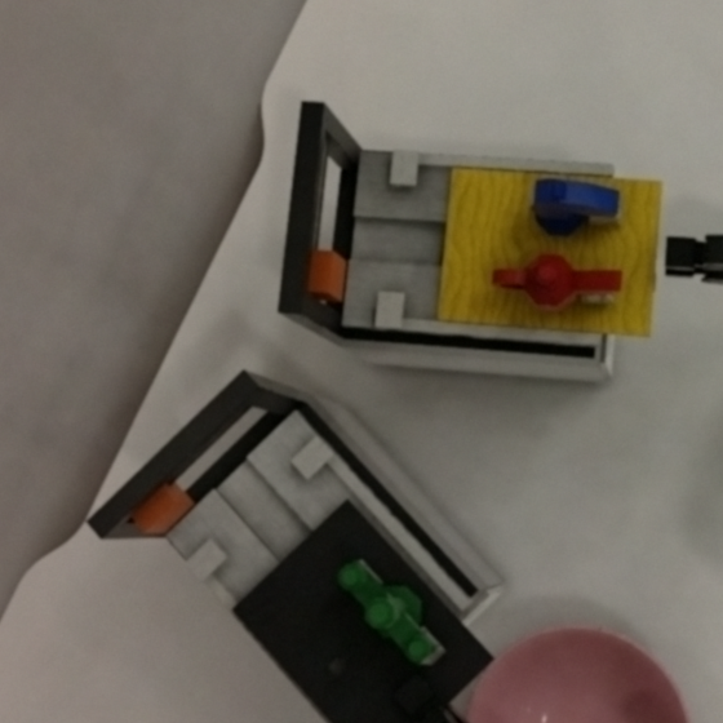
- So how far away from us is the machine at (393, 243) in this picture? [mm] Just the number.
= 894
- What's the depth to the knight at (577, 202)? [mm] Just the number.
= 804
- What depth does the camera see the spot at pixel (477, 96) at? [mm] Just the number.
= 1063
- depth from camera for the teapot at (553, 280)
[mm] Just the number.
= 804
